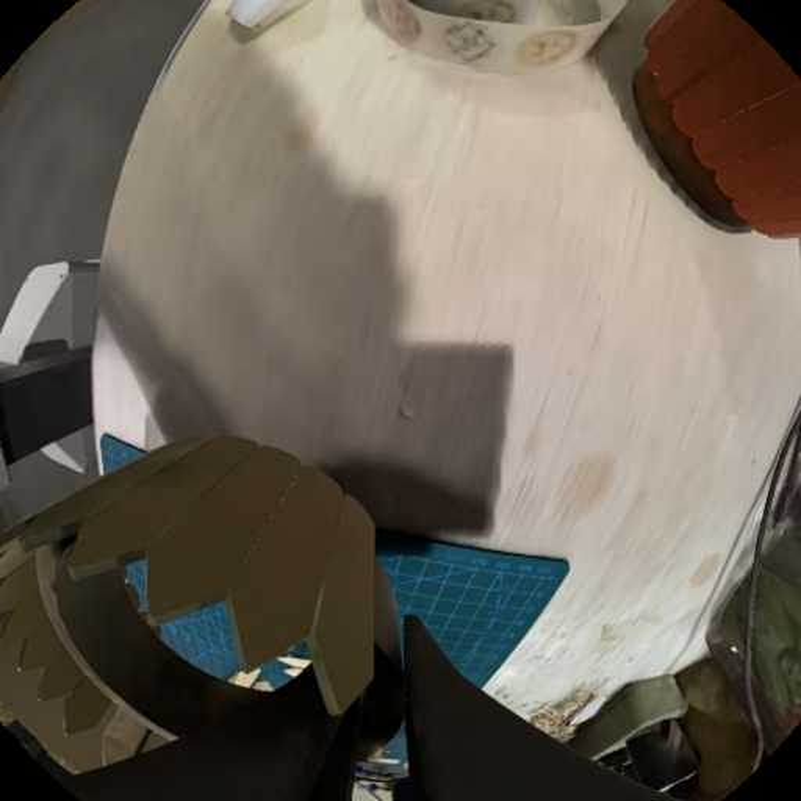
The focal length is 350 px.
With respect to the gripper tips, the lateral displacement of the cable is 21 cm right.
The gripper's remaining advance to be level with the cable is 3 cm.
In the tool frame, the up-or-down offset from the tool line to the cable is 3 cm up.
